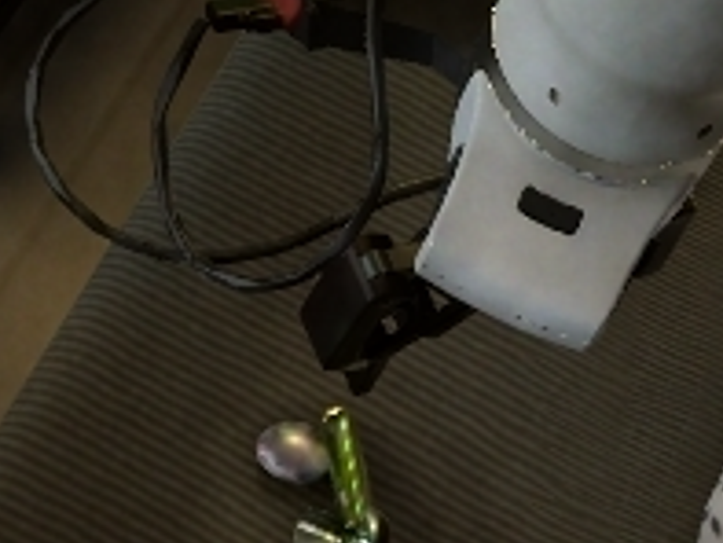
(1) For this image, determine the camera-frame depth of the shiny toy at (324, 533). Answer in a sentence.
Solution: The z-distance from the camera to the shiny toy at (324, 533) is 96.5 centimetres.
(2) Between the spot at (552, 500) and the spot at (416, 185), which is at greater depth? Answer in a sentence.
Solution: Of the spot at (552, 500) and the spot at (416, 185), the more remote from the camera is the spot at (552, 500).
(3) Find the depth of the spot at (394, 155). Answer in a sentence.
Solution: Looking through the camera, the spot at (394, 155) is about 110.3 centimetres away.
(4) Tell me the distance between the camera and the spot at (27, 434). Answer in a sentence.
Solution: From where the picture was taken, the spot at (27, 434) is about 98.4 centimetres away.
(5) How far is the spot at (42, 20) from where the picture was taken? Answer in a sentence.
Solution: From where the picture was taken, the spot at (42, 20) is about 165.6 centimetres away.
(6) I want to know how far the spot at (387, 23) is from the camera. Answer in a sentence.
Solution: Along the camera's viewing axis, the spot at (387, 23) is 74.1 centimetres out.
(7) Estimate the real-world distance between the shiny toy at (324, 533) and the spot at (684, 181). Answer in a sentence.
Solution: The segment joining the shiny toy at (324, 533) and the spot at (684, 181) has a length of 33.1 centimetres.
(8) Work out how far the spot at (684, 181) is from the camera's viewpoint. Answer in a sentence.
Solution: The camera is separated from the spot at (684, 181) by 69.4 centimetres.
